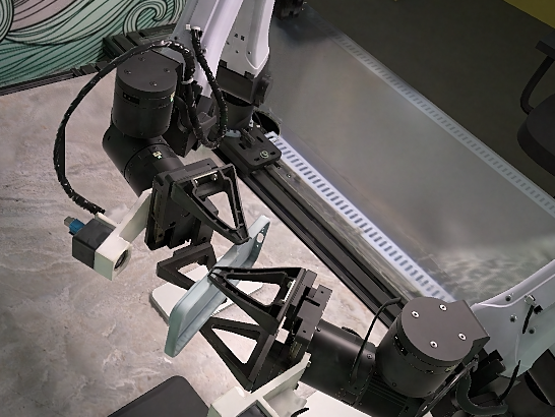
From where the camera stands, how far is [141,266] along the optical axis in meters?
0.837

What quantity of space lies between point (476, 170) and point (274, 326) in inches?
31.63

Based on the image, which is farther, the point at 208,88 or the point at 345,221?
the point at 345,221

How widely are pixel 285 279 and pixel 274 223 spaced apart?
432 millimetres

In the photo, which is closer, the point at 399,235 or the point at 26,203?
the point at 26,203

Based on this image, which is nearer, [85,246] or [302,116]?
[85,246]

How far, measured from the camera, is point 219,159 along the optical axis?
3.363 ft

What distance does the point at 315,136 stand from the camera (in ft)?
3.708

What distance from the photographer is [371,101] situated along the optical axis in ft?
4.127

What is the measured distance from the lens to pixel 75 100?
0.546 m

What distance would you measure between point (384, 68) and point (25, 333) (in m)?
0.931

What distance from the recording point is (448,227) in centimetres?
105.4

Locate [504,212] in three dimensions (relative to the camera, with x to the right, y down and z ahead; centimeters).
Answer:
(40.2, 0.7, 112.3)

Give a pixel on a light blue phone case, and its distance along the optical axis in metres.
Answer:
(185, 308), 0.505 metres

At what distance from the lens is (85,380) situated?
0.706m

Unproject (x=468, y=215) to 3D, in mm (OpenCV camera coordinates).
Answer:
(327, 12, 1090)

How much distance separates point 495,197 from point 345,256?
36.5 centimetres

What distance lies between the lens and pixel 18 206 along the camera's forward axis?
2.795 feet
